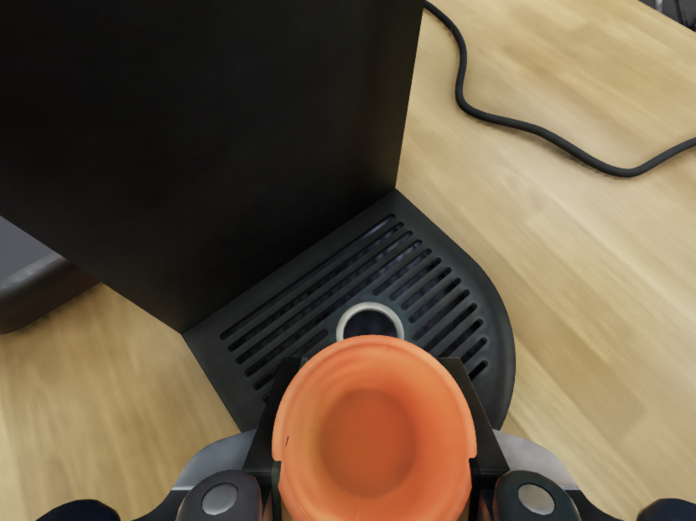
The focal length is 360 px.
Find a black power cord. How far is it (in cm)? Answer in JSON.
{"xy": [506, 121], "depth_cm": 24.4}
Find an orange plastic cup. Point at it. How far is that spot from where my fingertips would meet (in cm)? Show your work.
Where the fingertips would meet: at (370, 387), depth ~ 10.3 cm
Orange plastic cup: at (395, 457), depth ~ 10.7 cm
Ahead = object depth - fingertip depth = 10.7 - 10.3 = 0.4 cm
Right of the fingertips ~ 0.7 cm
Down from the fingertips ~ 2.2 cm
Distance = sqrt(ahead**2 + right**2 + down**2) = sqrt(0.4**2 + 0.7**2 + 2.2**2) = 2.3 cm
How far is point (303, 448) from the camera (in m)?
0.084
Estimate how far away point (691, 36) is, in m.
0.306
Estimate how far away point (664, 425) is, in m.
0.164
